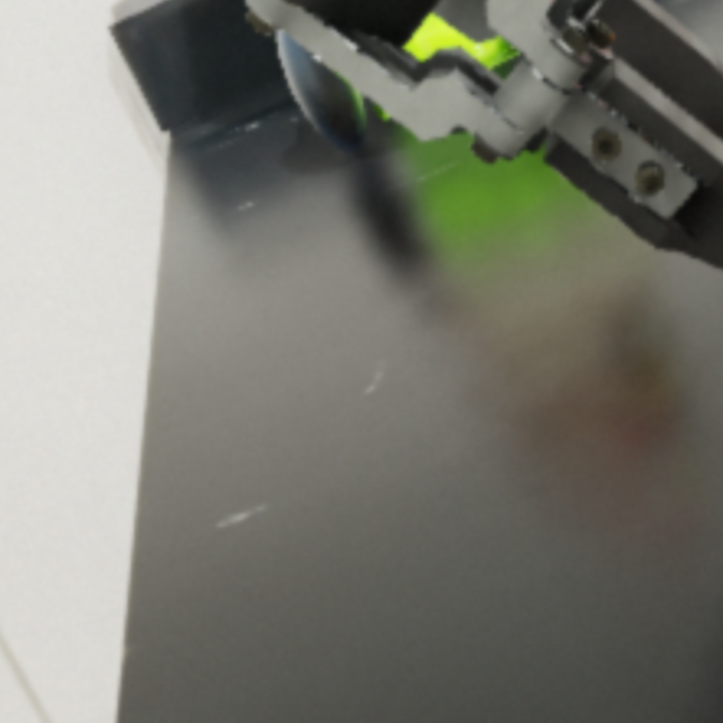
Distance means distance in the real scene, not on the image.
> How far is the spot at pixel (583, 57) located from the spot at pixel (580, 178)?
Around 2.6 cm.
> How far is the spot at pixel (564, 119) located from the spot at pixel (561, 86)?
Around 1.4 cm.
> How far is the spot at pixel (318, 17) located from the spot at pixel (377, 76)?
Around 1.4 cm.
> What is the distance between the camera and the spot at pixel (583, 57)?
33.2 cm, roughly.
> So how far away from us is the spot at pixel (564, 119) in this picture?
About 34.6 cm.
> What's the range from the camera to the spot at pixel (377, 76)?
The spot at pixel (377, 76) sits about 34.0 cm away.
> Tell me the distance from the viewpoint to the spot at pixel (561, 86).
33.3 cm or so.
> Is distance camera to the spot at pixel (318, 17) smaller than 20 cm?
No
